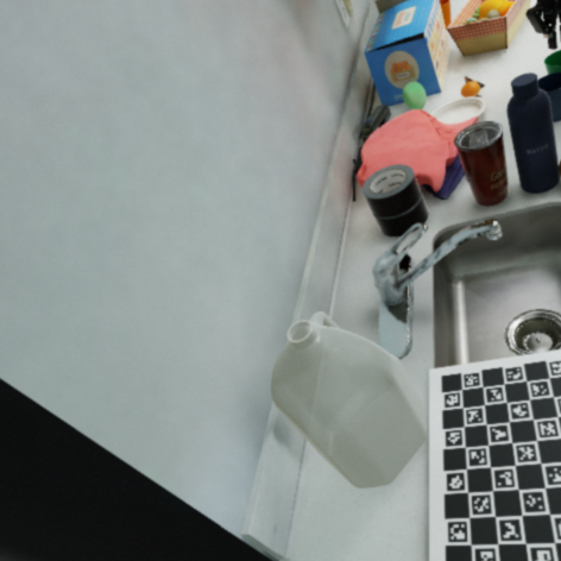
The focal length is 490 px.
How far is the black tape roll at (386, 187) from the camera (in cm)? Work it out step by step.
Real size: about 10.9 cm
Edges: (367, 203), (415, 178)
Apparent size = sqrt((415 - 367)^2 + (203 - 178)^2) = 54 px
Distance from the camera = focal length * real size / apparent size = 490 * 10.9 / 54 = 98.9 cm
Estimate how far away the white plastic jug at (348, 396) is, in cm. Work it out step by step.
Real size: about 14.6 cm
Edges: (306, 439), (391, 354)
Apparent size = sqrt((391 - 306)^2 + (439 - 354)^2) = 120 px
Distance from the camera = focal length * real size / apparent size = 490 * 14.6 / 120 = 59.6 cm
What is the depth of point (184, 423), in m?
0.561
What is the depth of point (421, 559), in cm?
60.8
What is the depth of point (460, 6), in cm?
181.5
